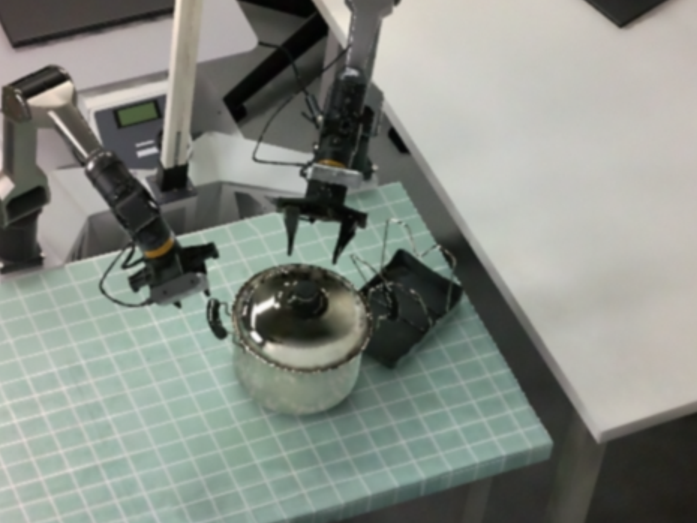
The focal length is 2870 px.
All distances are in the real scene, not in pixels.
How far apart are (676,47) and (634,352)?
744 millimetres

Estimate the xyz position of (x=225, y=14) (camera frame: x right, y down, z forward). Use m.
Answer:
(-0.217, -0.437, 5.073)

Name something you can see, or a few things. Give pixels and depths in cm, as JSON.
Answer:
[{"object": "black rack", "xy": [412, 280], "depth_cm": 478.6}, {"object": "silver pot lid", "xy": [329, 328], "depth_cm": 448.8}]

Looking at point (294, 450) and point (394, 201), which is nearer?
point (294, 450)

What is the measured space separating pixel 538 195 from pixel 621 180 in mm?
155

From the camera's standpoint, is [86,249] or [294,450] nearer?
[294,450]

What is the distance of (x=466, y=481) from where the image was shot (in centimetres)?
457.5

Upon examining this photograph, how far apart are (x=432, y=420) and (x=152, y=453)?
0.457 meters

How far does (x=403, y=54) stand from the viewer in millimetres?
5147

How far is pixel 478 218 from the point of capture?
490.3 cm

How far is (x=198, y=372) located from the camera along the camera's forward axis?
4.612 metres

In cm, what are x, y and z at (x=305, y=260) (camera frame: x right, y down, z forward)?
(-7.3, -0.3, 479.4)

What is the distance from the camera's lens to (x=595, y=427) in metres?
4.639

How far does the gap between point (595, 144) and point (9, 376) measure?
1.156 metres

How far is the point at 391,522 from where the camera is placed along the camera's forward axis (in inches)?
211.91

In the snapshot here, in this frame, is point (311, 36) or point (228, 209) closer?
point (228, 209)

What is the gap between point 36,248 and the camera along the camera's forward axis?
4702 millimetres

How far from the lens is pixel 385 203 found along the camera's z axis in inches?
192.90
